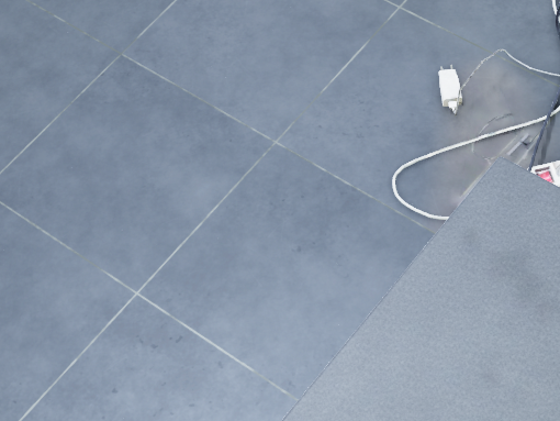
Q: What's the depth of the surface at (460, 417) in this frame? Report lengths in metres. Round it.
A: roughly 1.8 m
Q: whether the surface at (486, 264) is farther from the viewer than the surface at (269, 339)
A: no
Q: Where along the depth axis is the white charger near (450, 78), counting from the camera? Report lengths in metres. Round it.
A: roughly 2.7 m
